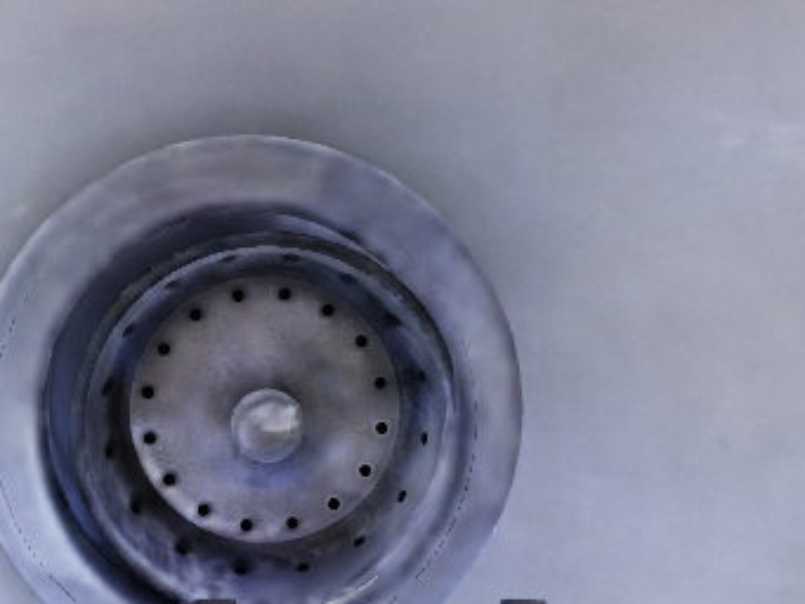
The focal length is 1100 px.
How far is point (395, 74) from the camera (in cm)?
22.0
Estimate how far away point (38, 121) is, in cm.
22.2
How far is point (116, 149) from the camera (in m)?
0.225
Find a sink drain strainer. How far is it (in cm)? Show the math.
Position in the image: (249, 355)
Opposite edges: (167, 594), (341, 245)
Size in the image = √((341 - 167)² + (594 - 245)²) = 390 px
Real size ≈ 8.1 cm
Distance from the camera = focal length × real size / size in the image = 1100 × 8.1 / 390 = 22.8 cm
